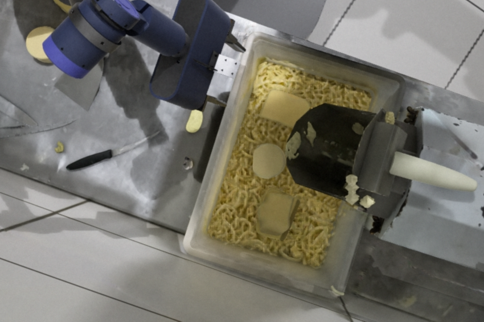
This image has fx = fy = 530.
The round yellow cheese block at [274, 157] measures 0.068m across.
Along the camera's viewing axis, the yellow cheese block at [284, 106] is 1.117m out.
